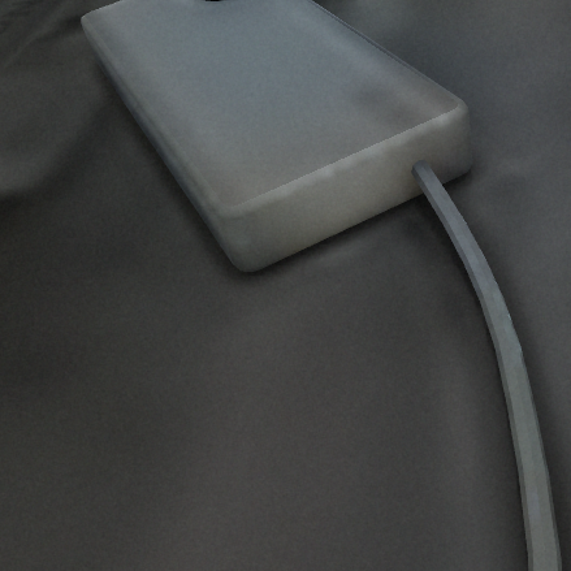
(1) What's the length of the vector from the white power strip seen at (246, 133) to the grey power cable seen at (475, 262)? Round it.
Solution: 11 cm.
(2) Camera distance of the spot at pixel (298, 107)? Round it.
Solution: 32 cm.
(3) I'd like to know the distance between the spot at pixel (375, 107) and the spot at pixel (324, 145). Round it.
Solution: 3 cm.
(4) Give me the depth of the grey power cable seen at (475, 262). Round it.
Solution: 27 cm.
(5) What's the distance between the spot at pixel (427, 176) and the spot at pixel (298, 107)? Round it.
Solution: 6 cm.
